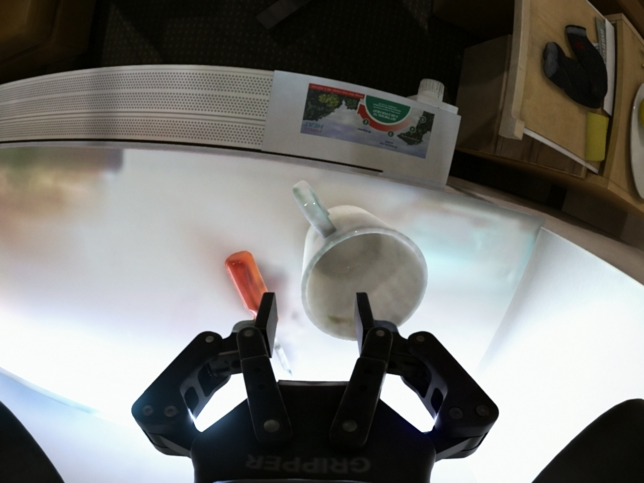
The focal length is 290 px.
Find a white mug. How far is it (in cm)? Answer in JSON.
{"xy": [357, 244], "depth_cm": 30.2}
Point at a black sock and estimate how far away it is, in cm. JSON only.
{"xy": [589, 77], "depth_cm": 29.2}
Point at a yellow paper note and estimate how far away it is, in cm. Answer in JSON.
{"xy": [601, 123], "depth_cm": 31.6}
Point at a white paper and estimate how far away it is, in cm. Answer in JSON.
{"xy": [609, 103], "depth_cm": 32.9}
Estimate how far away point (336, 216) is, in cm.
24.1
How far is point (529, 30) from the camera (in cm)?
28.4
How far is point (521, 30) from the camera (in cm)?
28.4
